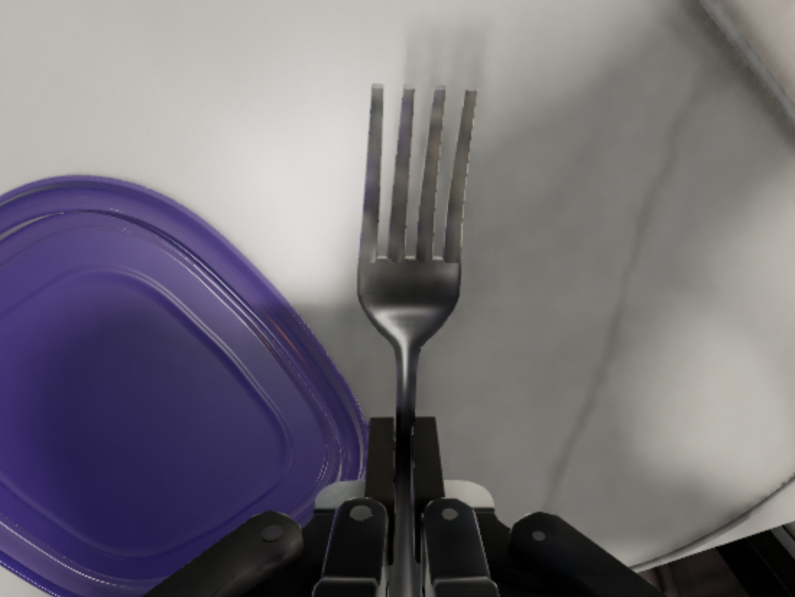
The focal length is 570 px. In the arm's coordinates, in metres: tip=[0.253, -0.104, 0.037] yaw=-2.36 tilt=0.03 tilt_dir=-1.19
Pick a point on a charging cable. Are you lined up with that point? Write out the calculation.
Charging cable: at (752, 61)
Spot straight below the gripper: (401, 373)
Error right in the picture ≈ 0.098 m
Error up in the picture ≈ 0.103 m
Picture right, in the arm's axes = (cos(yaw), sin(yaw)) = (cos(-2.36), sin(-2.36)) = (-0.710, -0.704)
Picture up, in the arm's axes = (-sin(yaw), cos(yaw)) = (0.704, -0.710)
Move = error right × picture right + error up × picture up = 0.098 × (-0.710, -0.704) + 0.103 × (0.704, -0.710) = (0.003, -0.142) m
New position = tip + move = (0.253, -0.104) + (0.003, -0.142) = (0.256, -0.246) m
Length of the move = √(0.003² + (-0.142)²) = 0.142 m
Lined up (within 0.02 m)? 0.142 ≥ 0.02, so no
